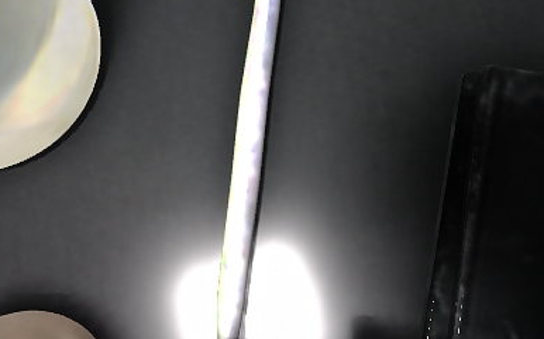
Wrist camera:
Query: In the actual world, point (19, 104) is how far from the white tapered rod seen at (241, 168)?
a) 485 mm
b) 227 mm
c) 50 mm
d) 106 mm
Result: c)
Query: How far apart, point to point, are point (450, 298) and point (454, 265)?
Result: 7 mm
Query: I need to know: is the white tapered rod seen at (241, 168) over 110 mm from the camera?
a) No
b) Yes
Result: b)
Query: From where this photo was taken, how far away is point (472, 194)?
a) 67 mm
b) 134 mm
Result: b)
Query: Does point (75, 44) sit beyond the 110 mm mark from the camera?
a) No
b) Yes
Result: b)
Query: Tell me how far into the scene point (260, 35) sits, measured from the camera.
a) 96 mm
b) 62 mm
c) 234 mm
d) 150 mm
Result: d)
